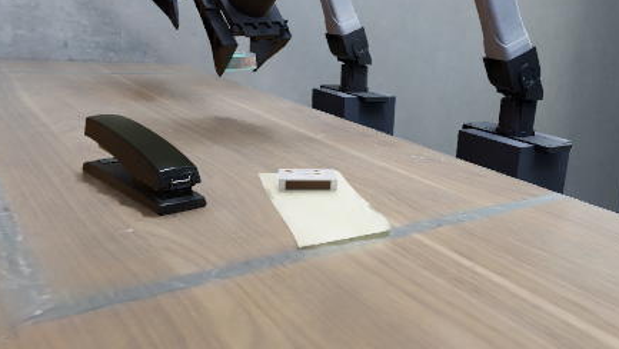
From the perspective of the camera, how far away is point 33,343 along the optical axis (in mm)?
303

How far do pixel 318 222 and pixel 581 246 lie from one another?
0.22m

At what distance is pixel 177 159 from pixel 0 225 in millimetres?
121

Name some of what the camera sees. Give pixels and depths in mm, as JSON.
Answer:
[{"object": "yellow paper", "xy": [299, 212], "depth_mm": 474}, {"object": "black stapler", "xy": [130, 170], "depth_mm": 502}]

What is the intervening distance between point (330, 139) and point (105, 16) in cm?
95.0

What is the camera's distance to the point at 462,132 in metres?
0.87

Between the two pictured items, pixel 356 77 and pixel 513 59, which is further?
pixel 356 77

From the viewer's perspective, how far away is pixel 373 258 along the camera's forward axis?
384 mm

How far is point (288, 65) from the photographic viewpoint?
1.73m

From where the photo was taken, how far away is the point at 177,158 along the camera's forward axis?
0.48 meters

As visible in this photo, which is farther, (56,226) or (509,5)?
(509,5)

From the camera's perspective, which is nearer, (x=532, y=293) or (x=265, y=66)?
(x=532, y=293)

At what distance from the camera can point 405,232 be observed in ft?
1.41

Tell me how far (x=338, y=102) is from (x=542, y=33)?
1.50 m

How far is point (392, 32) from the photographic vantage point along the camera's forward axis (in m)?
1.87

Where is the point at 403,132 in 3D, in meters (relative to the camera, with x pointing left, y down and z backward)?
(-0.375, -0.163, -2.002)

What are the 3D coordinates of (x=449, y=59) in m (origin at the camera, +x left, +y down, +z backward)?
(-0.561, -0.458, -2.015)

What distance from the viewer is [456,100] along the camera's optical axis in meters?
2.09
